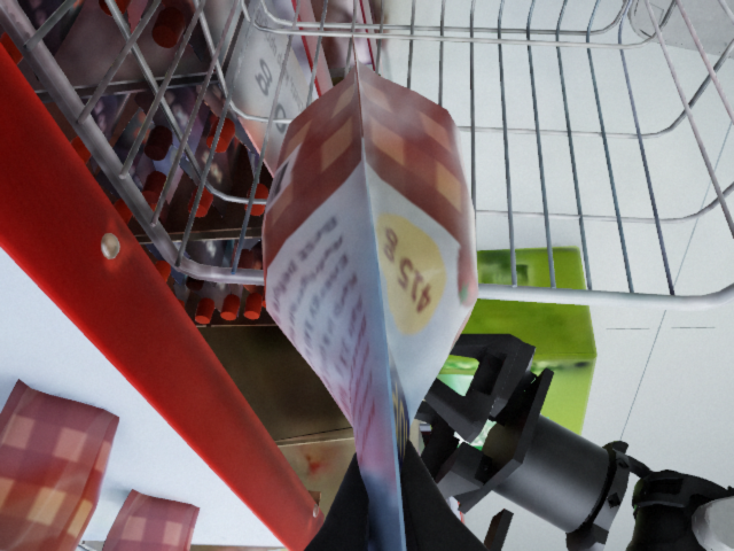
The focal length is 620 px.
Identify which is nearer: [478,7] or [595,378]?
[478,7]

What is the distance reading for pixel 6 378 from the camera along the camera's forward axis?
310 mm

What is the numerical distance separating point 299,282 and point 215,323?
538mm

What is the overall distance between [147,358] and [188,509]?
219mm

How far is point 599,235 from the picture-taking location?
1.40 metres

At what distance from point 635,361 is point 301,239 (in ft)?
6.01

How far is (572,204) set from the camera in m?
1.33

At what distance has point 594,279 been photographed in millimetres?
1522

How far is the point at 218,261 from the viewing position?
0.64m

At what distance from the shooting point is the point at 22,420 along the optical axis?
0.30 m

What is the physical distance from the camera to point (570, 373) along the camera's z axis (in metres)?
1.30

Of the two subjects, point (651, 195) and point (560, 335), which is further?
point (560, 335)

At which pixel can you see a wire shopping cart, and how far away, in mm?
[70, 100], 236 mm

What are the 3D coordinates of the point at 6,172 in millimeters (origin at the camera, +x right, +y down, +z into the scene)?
(-113, -32, 195)

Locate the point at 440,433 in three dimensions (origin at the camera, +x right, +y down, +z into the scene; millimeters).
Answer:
(53, 113, 446)

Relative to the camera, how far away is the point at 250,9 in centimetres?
49.1

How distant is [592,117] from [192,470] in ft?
3.34

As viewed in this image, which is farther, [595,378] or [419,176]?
[595,378]
